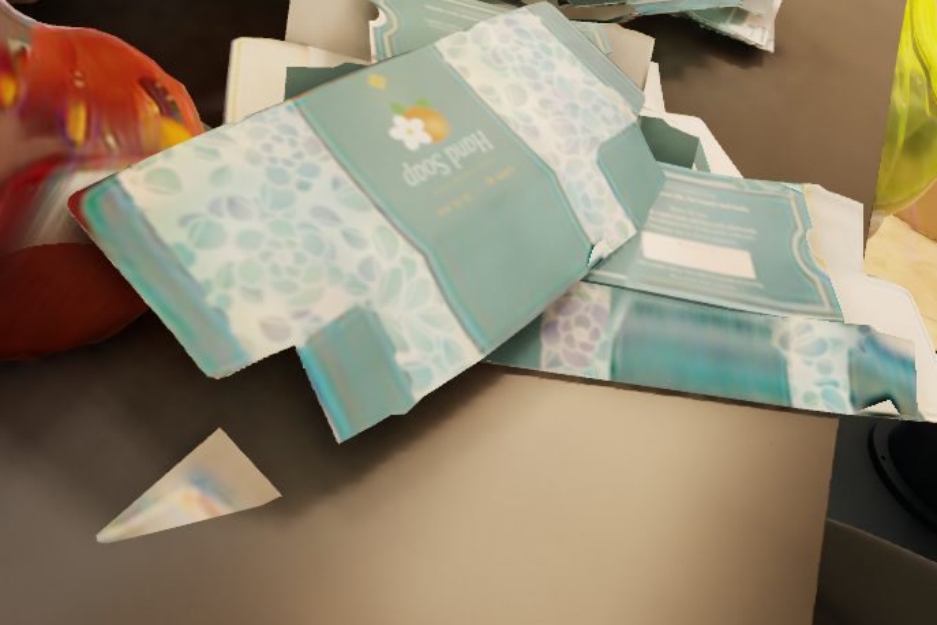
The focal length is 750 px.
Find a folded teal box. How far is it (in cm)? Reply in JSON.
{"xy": [295, 236], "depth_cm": 14.3}
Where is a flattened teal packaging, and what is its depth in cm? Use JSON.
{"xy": [645, 311], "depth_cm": 17.9}
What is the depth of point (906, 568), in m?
0.57
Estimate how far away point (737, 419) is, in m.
0.17
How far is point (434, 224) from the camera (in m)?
0.16
